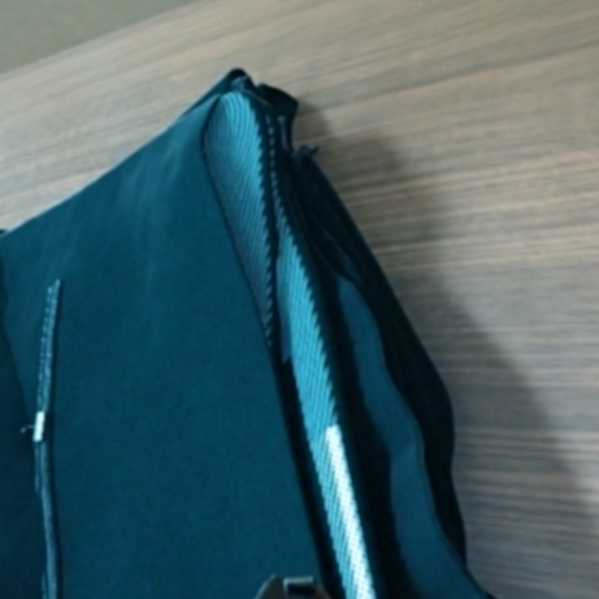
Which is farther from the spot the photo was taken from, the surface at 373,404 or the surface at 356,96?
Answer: The surface at 356,96
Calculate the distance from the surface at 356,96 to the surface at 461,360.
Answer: Approximately 14.1 centimeters
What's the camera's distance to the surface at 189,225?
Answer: Approximately 28.1 centimeters
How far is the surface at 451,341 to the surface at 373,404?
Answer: Approximately 5.7 centimeters
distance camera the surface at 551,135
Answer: Approximately 29.9 centimeters
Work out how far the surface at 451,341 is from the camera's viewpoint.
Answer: Approximately 28.3 centimeters
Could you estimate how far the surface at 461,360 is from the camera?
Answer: Approximately 27.8 centimeters
